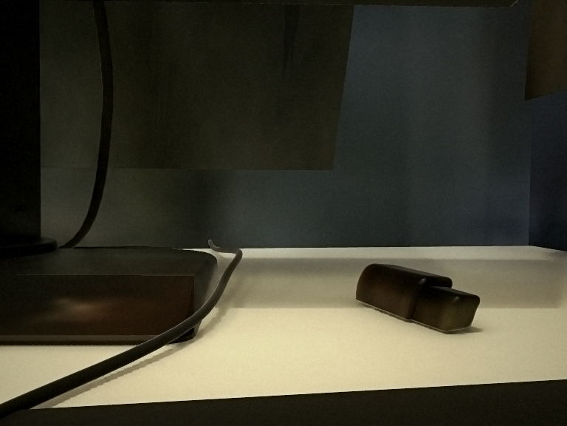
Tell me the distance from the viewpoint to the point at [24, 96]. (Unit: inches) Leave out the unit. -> 13.4
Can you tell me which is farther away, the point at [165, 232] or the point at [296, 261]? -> point at [165, 232]
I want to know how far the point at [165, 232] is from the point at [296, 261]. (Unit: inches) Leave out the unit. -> 6.2
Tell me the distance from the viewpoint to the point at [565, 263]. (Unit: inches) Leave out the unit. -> 16.9
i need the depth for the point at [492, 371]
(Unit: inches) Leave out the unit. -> 6.7
